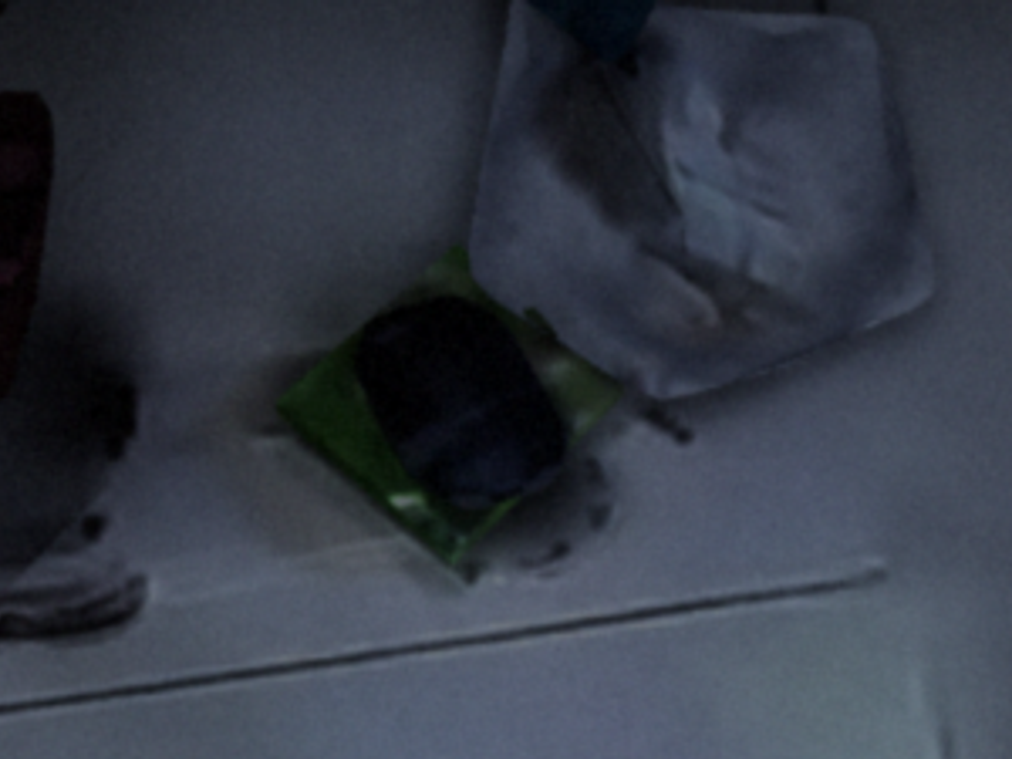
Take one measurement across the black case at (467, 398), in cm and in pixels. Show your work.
Actual size ≈ 6.4 cm
Edge pixels: (388, 439), (530, 367)
Size in pixels = √((530 - 388)² + (439 - 367)²) = 159 px
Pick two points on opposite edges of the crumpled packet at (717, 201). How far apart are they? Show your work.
Actual size ≈ 18.0 cm
Edge pixels: (475, 196), (920, 206)
Size in pixels = √((920 - 475)² + (206 - 196)²) = 445 px
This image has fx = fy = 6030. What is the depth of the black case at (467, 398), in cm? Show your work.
Distance = focal length × actual size / size in pixels = 6030 × 6.4 / 159 = 242.7 cm
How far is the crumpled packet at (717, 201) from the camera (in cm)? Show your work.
Distance = focal length × actual size / size in pixels = 6030 × 18.0 / 445 = 243.9 cm
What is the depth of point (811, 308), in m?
2.436
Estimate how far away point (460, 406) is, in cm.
240.0
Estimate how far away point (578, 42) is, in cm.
248.8
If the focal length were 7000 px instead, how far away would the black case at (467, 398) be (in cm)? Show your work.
Distance = focal length × actual size / size in pixels = 7000 × 6.4 / 159 = 281.8 cm
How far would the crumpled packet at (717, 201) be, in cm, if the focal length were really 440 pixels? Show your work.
Distance = focal length × actual size / size in pixels = 440 × 18.0 / 445 = 17.8 cm
